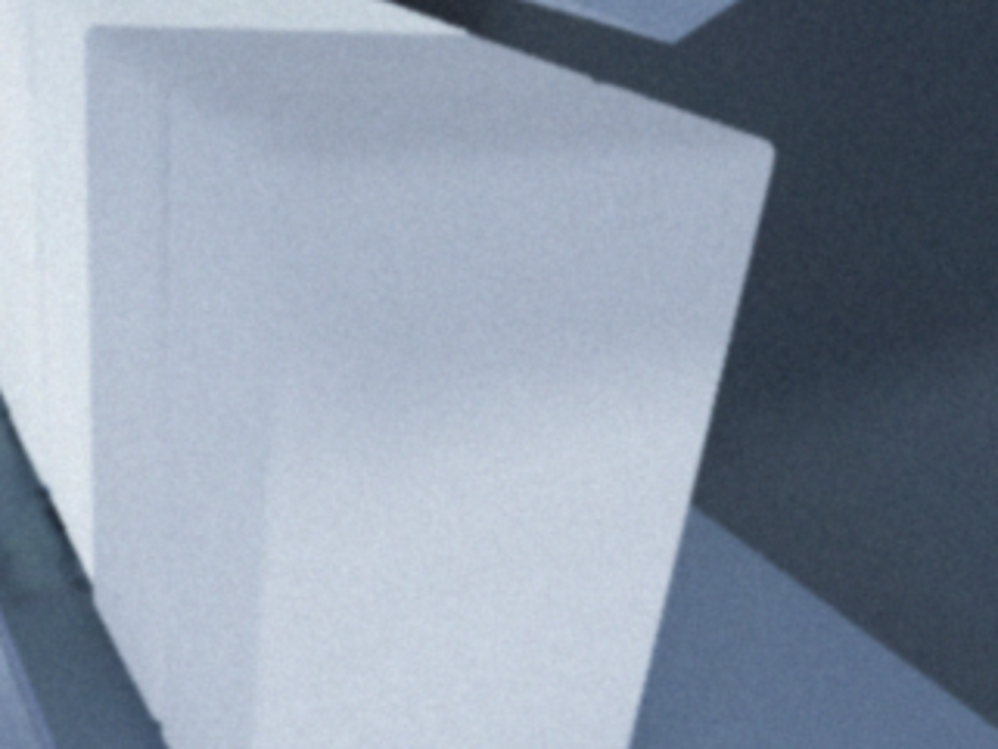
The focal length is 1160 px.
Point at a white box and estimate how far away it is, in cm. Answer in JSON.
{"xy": [499, 529], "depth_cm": 28.8}
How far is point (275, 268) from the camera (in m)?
0.229
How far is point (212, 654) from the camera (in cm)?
29.6
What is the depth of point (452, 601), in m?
0.291
